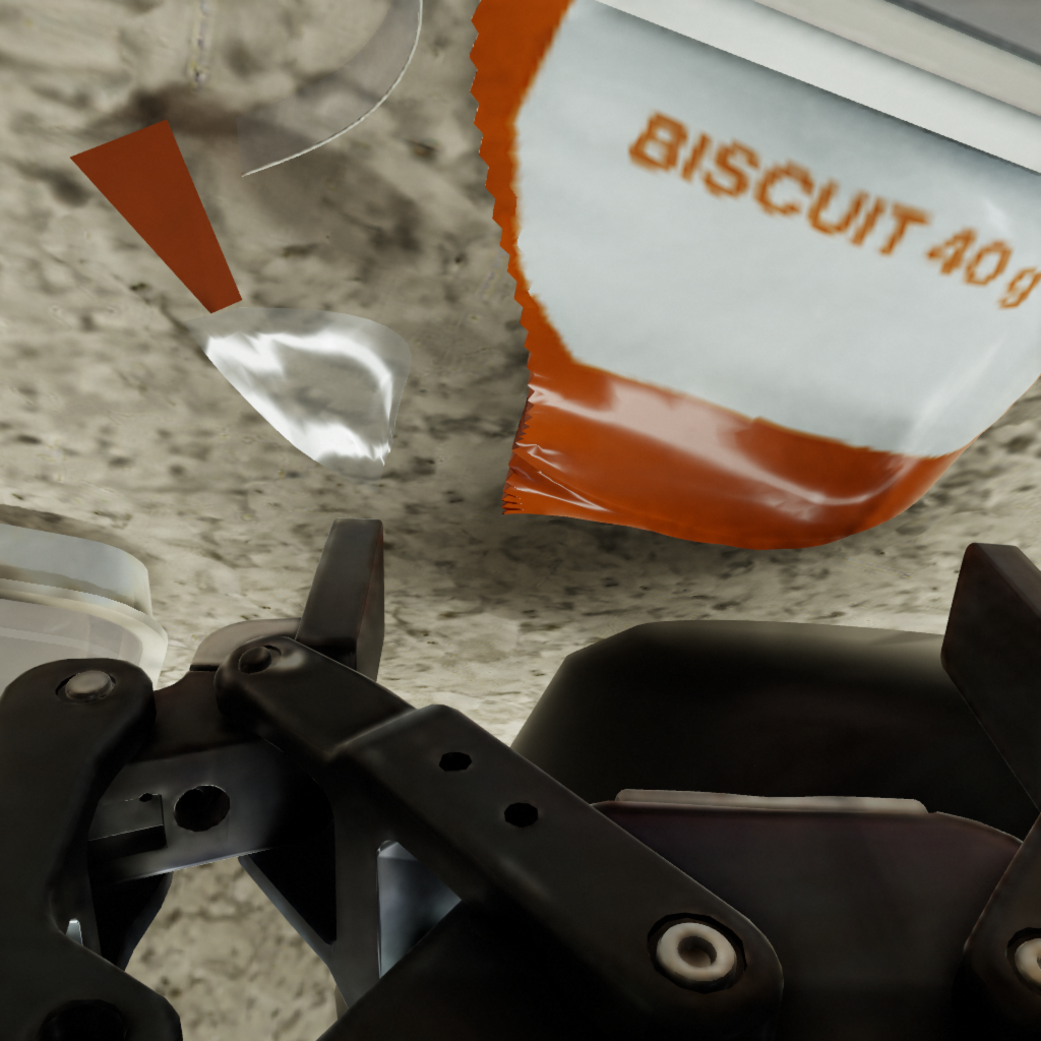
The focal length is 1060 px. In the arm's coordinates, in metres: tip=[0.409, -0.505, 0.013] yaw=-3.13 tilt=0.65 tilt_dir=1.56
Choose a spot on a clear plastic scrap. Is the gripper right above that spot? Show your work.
Clear plastic scrap: at (350, 383)
Where the gripper would land: (655, 471)
Offset right in the image: about -0.054 m
Offset up in the image: about -0.005 m (measured in the arm's xy plane; from this camera angle, the point appears above the landing spot)
Image right, in the arm's axes = (cos(yaw), sin(yaw)) = (cos(-3.13), sin(-3.13)) = (-1.000, -0.012)
Image up, in the arm's axes = (-sin(yaw), cos(yaw)) = (0.012, -1.000)
Move = offset right * image right + offset up * image up = -0.054 * (-1.000, -0.012) + (-0.005) * (0.012, -1.000) = (0.054, 0.006) m
Goal = tip + move = (0.409, -0.505) + (0.054, 0.006) = (0.463, -0.499) m
Distance to move = sqrt(0.054^2 + 0.006^2) = 0.054 m
Lined up (within 0.02 m)? 0.054 >= 0.02, so no
